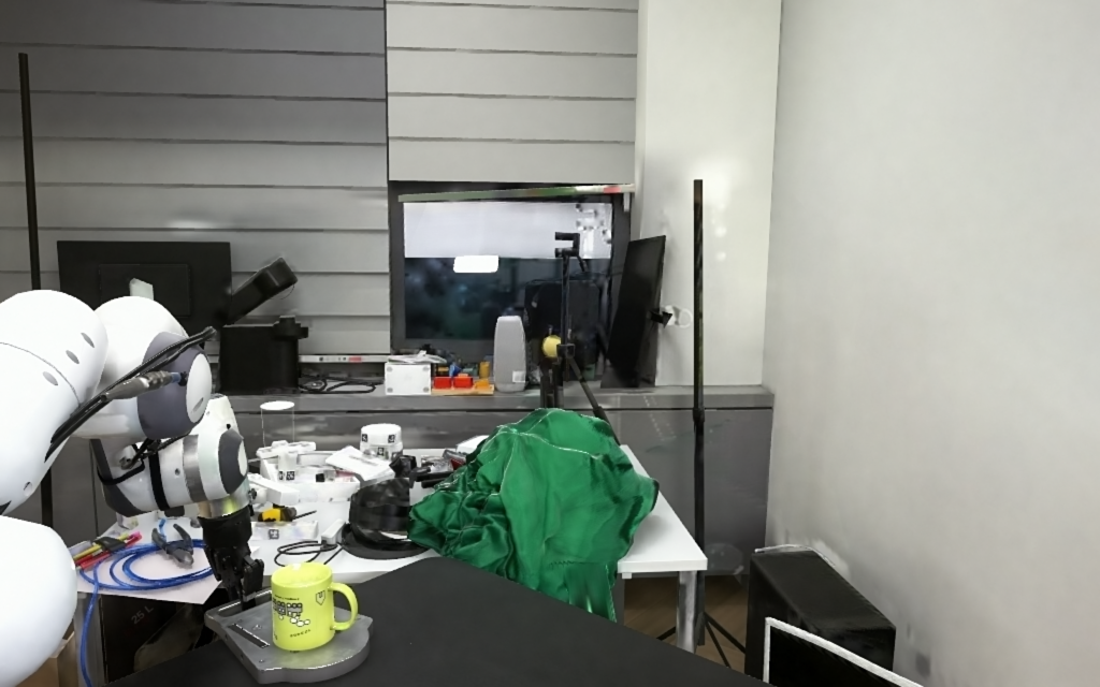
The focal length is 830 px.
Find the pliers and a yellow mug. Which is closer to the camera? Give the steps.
Pliers: at (181, 552), depth ~ 155.8 cm
Yellow mug: at (299, 584), depth ~ 116.2 cm
Compare the depths: 116.2 < 155.8
Answer: yellow mug
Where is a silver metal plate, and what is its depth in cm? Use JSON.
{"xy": [257, 655], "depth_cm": 115.2}
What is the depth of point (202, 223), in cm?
283.8
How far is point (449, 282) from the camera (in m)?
2.994
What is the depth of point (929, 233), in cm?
192.2
